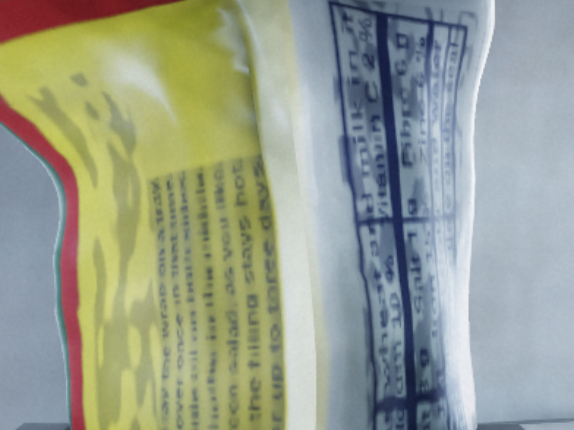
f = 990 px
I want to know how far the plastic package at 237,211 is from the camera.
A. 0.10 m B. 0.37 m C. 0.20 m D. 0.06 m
A. 0.10 m
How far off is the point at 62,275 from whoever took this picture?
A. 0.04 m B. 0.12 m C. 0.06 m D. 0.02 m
B. 0.12 m
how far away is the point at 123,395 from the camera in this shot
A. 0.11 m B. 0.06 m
A. 0.11 m
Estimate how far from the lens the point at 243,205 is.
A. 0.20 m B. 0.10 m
B. 0.10 m
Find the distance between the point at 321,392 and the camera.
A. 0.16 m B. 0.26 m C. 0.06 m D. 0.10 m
D. 0.10 m
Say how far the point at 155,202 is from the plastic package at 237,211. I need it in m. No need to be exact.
0.01 m.
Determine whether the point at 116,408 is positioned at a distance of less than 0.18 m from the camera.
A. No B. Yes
B. Yes
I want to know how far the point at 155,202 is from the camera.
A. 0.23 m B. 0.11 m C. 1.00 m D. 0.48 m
B. 0.11 m
